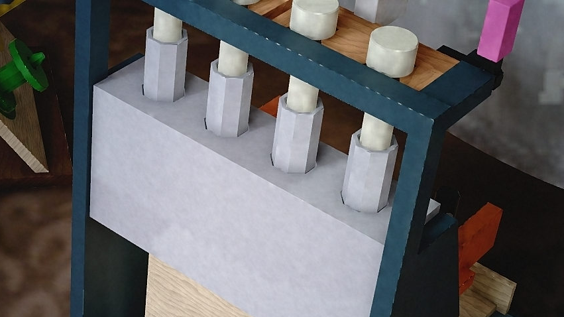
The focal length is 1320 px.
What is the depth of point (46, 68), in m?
1.205
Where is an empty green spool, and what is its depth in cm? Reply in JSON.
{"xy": [20, 67], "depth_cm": 104.4}
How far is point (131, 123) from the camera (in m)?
0.768
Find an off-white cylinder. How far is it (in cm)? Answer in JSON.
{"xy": [388, 42], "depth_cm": 64.5}
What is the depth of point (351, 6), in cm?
114.7
